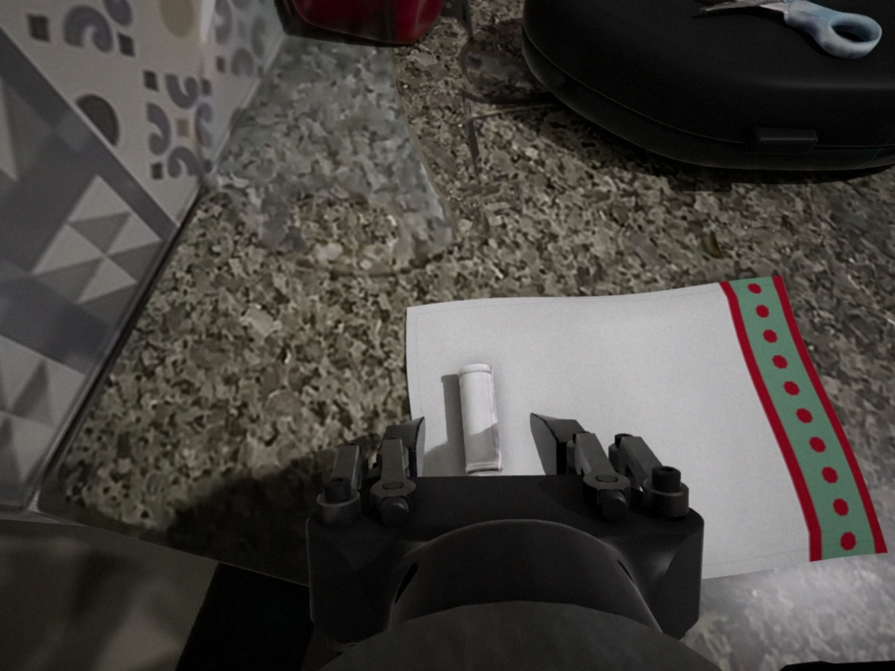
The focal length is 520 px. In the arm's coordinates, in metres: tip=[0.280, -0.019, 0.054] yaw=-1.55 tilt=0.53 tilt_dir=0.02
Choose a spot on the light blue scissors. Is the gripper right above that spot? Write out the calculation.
Light blue scissors: at (811, 22)
Where the gripper would land: (476, 427)
Gap right in the picture ≈ 0.186 m
Gap up in the picture ≈ 0.202 m
Picture right, in the arm's axes = (cos(yaw), sin(yaw)) = (cos(-1.55), sin(-1.55)) = (0.021, -1.000)
Picture up, in the arm's axes = (-sin(yaw), cos(yaw)) = (1.000, 0.021)
Move = gap right × picture right + gap up × picture up = 0.186 × (0.021, -1.000) + 0.202 × (1.000, 0.021) = (0.206, -0.182) m
Target = tip + move = (0.280, -0.019) + (0.206, -0.182) = (0.486, -0.201) m
Length of the move = √(0.206² + (-0.182)²) = 0.275 m
Lined up (within 0.02 m)? 0.275 ≥ 0.02, so no
